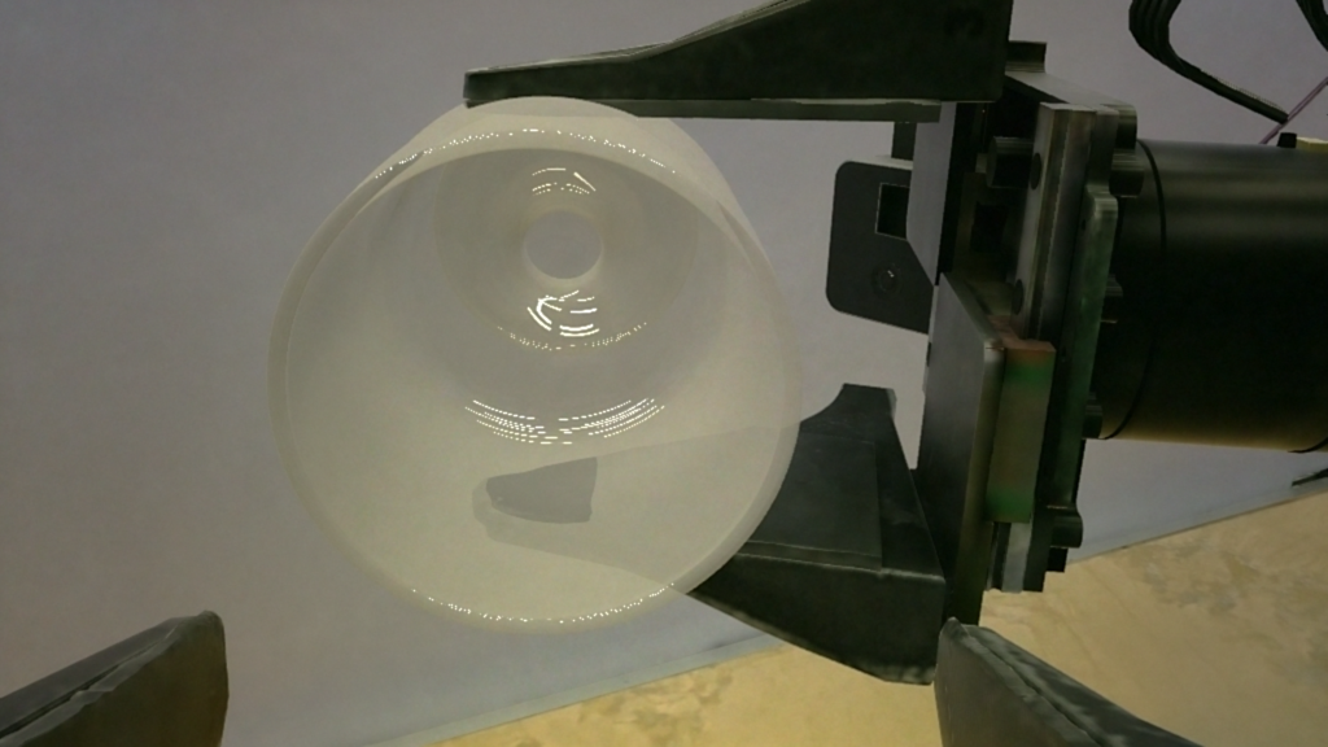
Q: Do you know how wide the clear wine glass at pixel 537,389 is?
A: roughly 6.8 centimeters
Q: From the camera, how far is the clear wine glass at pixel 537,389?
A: roughly 22.8 centimeters
